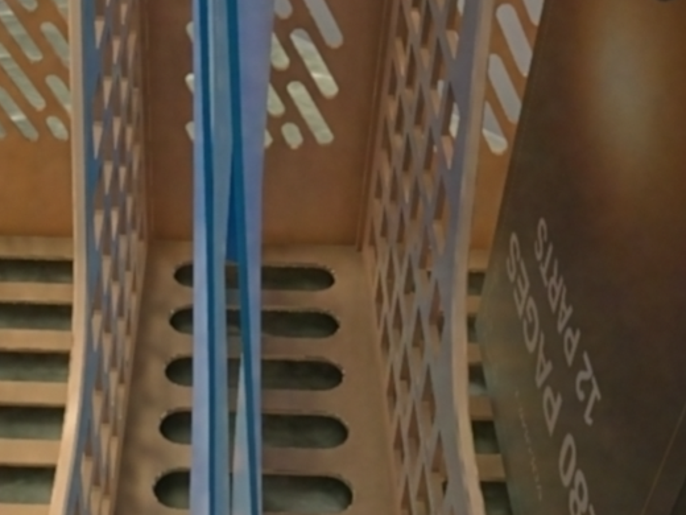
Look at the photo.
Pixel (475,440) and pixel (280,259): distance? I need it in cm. 9.6
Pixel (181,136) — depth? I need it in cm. 37.2
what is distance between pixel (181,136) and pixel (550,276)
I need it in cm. 14.4
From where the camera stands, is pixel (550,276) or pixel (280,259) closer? pixel (550,276)
